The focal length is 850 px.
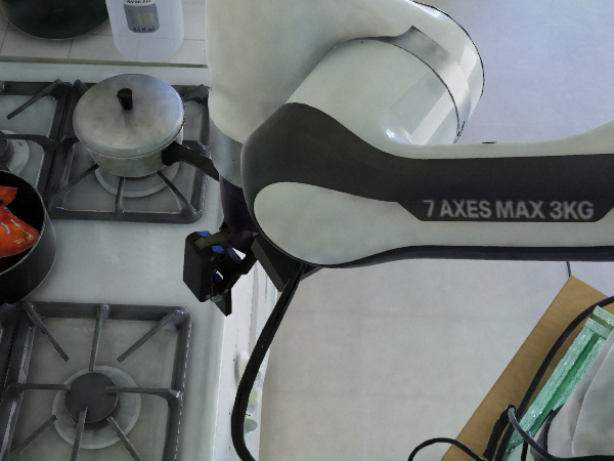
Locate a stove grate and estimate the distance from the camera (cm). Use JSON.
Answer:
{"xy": [9, 400], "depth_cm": 105.9}

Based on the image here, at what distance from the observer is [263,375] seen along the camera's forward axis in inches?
49.60

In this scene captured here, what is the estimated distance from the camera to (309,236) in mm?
455

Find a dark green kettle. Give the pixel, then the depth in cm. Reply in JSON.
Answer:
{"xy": [33, 3], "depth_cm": 136.2}

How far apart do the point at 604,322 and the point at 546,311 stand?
7.7 centimetres

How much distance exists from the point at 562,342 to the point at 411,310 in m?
1.139

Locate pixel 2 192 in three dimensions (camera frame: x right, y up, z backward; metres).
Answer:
(-0.414, 0.052, -1.148)

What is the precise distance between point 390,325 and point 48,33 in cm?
116.1

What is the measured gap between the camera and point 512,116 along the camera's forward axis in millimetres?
2609

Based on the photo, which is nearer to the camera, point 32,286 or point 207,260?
point 207,260

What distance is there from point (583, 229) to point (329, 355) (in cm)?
175.5

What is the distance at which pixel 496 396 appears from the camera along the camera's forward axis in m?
1.063

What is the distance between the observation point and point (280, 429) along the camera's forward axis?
200.7 cm

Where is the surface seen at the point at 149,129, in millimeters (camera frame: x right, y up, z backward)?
(-221, 142, -1194)

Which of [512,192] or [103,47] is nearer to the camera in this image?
[512,192]

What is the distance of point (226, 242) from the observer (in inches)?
26.36

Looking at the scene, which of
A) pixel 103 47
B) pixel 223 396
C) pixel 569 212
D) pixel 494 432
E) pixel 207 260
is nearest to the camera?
pixel 569 212

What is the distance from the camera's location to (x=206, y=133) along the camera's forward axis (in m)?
1.312

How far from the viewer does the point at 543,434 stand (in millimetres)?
841
